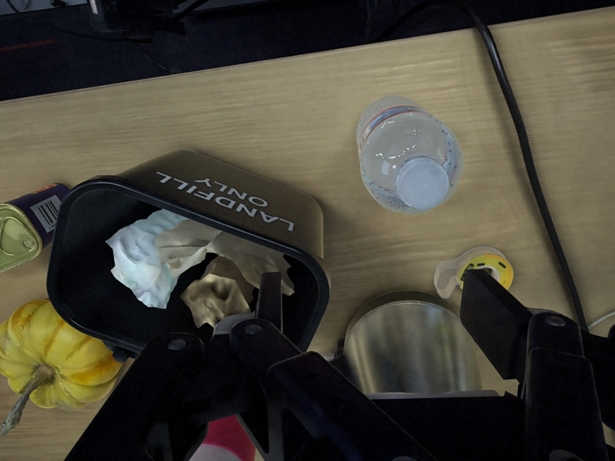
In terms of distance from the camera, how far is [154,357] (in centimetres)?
10.3

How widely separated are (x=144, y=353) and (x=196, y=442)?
0.086 feet

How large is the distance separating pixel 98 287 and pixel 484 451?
0.349m

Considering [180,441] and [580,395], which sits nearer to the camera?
[580,395]

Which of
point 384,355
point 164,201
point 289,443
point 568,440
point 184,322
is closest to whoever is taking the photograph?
point 568,440

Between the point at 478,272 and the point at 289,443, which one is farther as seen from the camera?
the point at 478,272

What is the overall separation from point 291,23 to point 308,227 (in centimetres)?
95.0

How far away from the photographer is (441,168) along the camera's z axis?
9.30 inches

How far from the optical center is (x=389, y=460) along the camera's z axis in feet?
0.228

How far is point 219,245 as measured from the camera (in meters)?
0.310

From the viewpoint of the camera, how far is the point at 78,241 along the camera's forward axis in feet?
1.071

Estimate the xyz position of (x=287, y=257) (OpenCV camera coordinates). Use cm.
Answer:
(-2.1, 2.9, 47.6)

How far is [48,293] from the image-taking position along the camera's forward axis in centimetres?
32.0

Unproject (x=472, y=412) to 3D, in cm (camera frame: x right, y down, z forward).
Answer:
(3.3, 3.7, 8.9)

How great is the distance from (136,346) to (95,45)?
114.0cm

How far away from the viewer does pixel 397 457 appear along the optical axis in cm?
7.0

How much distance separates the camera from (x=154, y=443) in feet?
0.280
